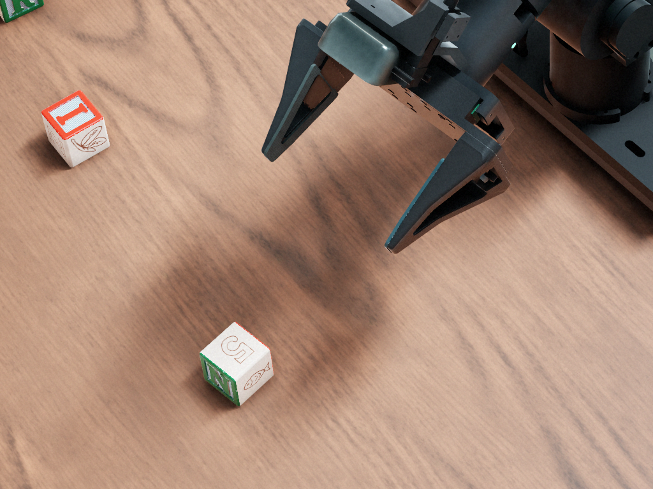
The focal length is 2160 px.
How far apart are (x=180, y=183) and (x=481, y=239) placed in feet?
0.648

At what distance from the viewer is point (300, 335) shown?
1318 mm

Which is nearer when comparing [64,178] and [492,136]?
[492,136]

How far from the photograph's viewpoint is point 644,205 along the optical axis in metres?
1.359

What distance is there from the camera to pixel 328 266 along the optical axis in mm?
1347

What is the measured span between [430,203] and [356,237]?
184mm

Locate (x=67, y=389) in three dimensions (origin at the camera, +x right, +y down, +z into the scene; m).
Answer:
(-0.156, 0.088, 1.306)

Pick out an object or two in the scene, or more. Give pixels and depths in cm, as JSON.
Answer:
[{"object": "white block", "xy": [235, 351], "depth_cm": 127.8}]

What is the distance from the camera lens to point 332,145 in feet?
4.600

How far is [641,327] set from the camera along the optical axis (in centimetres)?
130.7

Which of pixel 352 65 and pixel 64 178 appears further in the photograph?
pixel 64 178

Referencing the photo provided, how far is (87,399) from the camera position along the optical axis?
51.23 inches

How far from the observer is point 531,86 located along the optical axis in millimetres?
1376

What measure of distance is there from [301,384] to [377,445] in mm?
62

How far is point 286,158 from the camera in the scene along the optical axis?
139.8cm

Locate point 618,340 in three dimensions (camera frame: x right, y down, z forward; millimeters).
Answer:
(176, 58, 1302)

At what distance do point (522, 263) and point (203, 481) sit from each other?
243 millimetres
